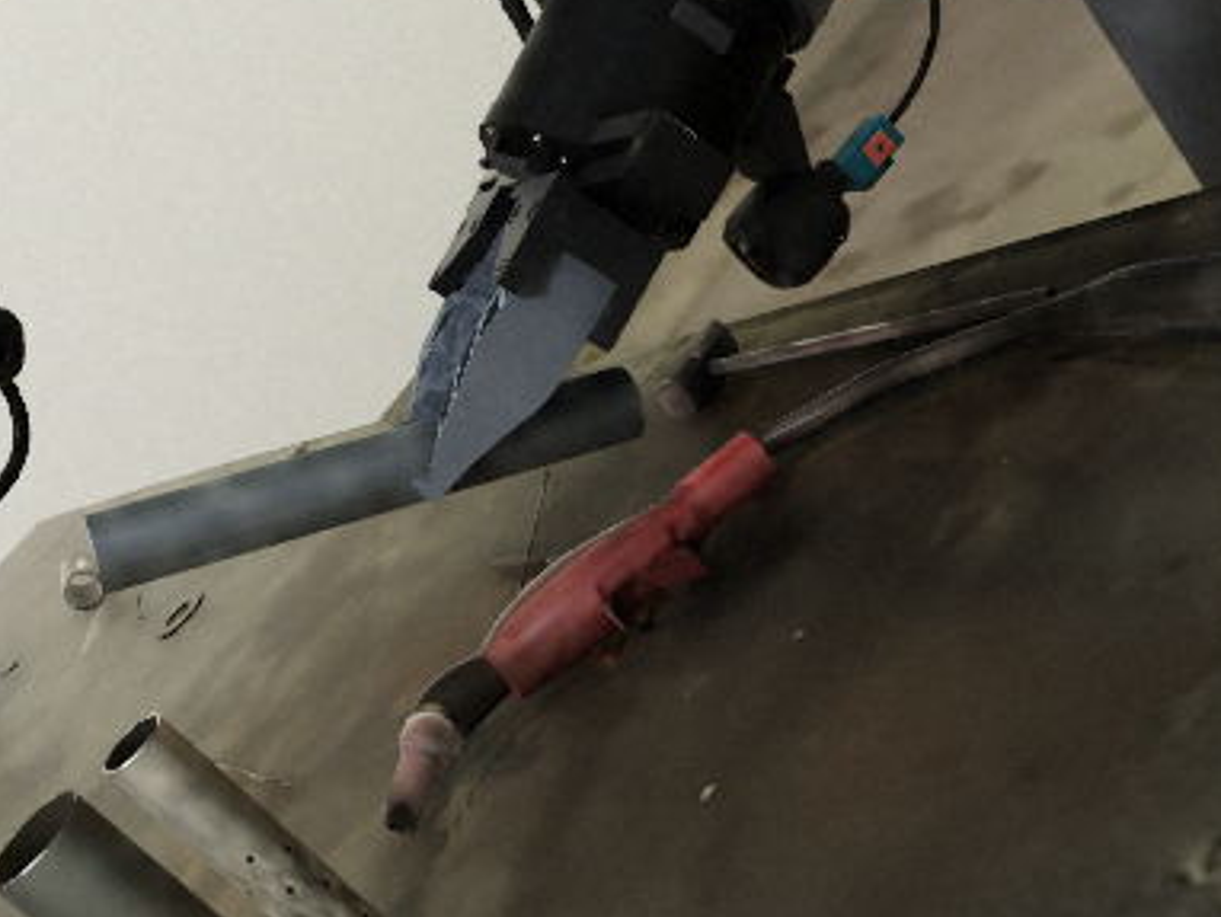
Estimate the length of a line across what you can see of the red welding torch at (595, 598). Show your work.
Real size ≈ 19.9 cm
Edges: (393, 777), (766, 448)
Size in the image = √((766 - 393)² + (777 - 448)²) = 497 px
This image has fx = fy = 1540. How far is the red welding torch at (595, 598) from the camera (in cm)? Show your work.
Depth = focal length · real size / size in the image = 1540 · 19.9 / 497 = 61.7 cm
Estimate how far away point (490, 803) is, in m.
0.60
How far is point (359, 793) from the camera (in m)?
0.69
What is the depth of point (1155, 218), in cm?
57.7
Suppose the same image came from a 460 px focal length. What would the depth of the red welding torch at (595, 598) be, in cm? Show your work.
Depth = focal length · real size / size in the image = 460 · 19.9 / 497 = 18.4 cm
